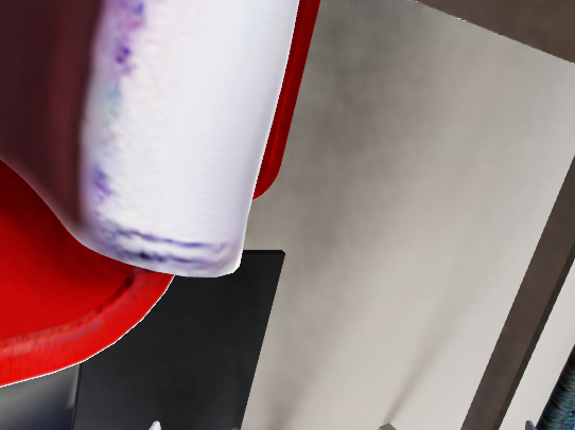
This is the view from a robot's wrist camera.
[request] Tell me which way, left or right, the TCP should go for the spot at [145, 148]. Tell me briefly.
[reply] Easy: left.
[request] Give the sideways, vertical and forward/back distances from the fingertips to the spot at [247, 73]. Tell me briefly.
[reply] 3.3 cm to the left, 6.4 cm up and 11.8 cm forward to get there.
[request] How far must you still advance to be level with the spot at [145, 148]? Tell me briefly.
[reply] 11.2 cm along the approach axis.
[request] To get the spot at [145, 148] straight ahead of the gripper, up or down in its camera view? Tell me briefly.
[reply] Move the hand up.
